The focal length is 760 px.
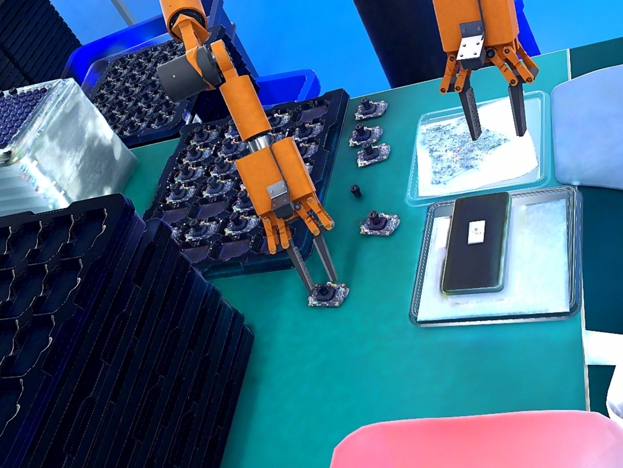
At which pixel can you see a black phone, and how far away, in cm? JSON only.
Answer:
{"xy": [472, 278], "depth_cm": 94.8}

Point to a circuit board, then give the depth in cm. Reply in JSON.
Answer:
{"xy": [323, 299], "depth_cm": 105.5}

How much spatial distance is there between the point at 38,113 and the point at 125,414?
2.279ft

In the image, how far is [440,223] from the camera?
3.440 feet

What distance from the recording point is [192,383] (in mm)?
949

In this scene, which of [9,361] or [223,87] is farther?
[223,87]

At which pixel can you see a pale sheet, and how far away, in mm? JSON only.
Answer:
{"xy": [547, 265], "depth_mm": 927}

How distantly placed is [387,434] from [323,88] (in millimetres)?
2351

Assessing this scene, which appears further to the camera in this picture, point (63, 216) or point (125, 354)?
point (63, 216)

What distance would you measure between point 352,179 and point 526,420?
26.76 inches

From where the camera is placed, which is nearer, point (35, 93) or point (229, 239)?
point (229, 239)

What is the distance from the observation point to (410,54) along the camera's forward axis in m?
1.519

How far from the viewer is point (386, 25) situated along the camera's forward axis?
1477 millimetres

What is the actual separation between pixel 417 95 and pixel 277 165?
384mm

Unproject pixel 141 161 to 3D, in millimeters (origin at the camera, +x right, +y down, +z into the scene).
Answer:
(-340, -145, 1527)

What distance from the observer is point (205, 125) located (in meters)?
1.485

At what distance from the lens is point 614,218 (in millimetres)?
951

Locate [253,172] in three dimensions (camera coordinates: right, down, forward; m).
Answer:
(-0.078, -0.083, 1.030)

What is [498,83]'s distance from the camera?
1.226 metres

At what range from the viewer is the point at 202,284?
99.0cm
